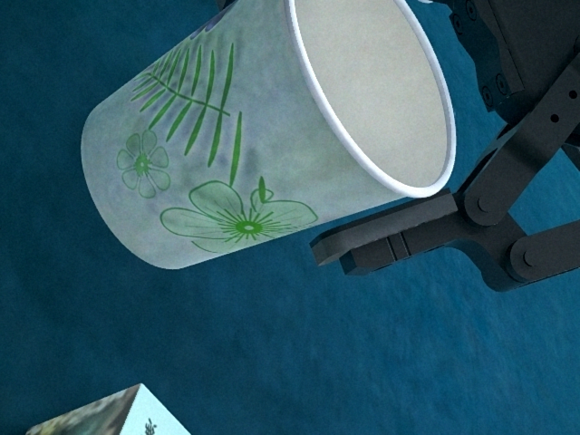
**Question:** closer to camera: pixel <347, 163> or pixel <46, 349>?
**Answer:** Pixel <347, 163>

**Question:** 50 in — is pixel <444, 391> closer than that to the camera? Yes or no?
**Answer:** Yes

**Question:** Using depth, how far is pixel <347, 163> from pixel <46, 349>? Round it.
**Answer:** 5 in

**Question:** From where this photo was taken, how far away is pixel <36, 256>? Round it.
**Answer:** 16 in

